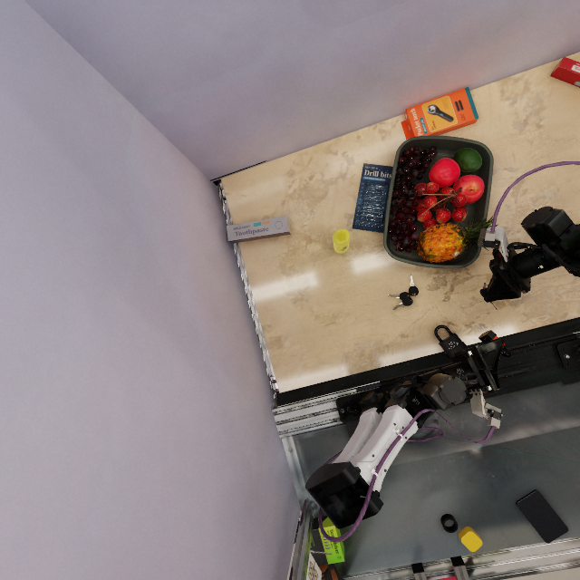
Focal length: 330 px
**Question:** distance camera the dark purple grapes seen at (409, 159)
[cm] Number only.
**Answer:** 94.5

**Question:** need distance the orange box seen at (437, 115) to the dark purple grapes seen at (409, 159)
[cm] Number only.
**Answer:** 14.7

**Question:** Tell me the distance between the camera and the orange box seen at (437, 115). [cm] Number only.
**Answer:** 94.4

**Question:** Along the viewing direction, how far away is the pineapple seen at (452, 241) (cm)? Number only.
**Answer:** 85.7

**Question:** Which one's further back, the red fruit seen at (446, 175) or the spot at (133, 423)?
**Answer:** red fruit seen at (446, 175)

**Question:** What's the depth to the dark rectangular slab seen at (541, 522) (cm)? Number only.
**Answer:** 88.1

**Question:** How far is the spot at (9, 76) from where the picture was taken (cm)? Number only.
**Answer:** 37.8

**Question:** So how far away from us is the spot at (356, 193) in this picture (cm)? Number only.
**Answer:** 99.9

